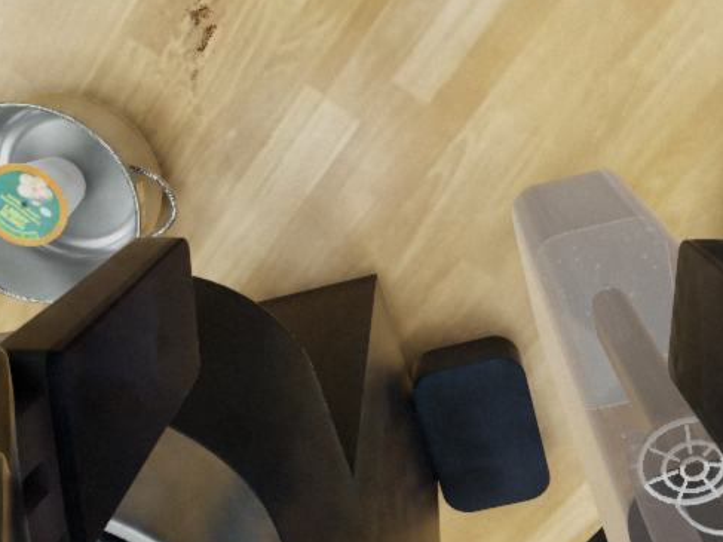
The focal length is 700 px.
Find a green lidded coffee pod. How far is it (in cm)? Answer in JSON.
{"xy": [6, 192], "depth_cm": 40.2}
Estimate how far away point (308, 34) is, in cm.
41.9
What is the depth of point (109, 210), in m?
0.452
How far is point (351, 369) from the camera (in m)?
0.363
